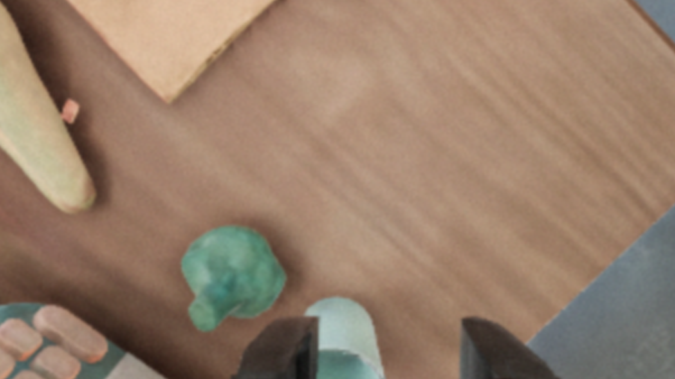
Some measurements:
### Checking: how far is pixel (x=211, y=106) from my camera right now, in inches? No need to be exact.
11 in.

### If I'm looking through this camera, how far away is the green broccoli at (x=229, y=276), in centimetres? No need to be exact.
27 cm.

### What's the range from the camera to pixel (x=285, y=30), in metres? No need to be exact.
0.28 m.

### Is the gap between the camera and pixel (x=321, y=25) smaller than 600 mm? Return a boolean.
True

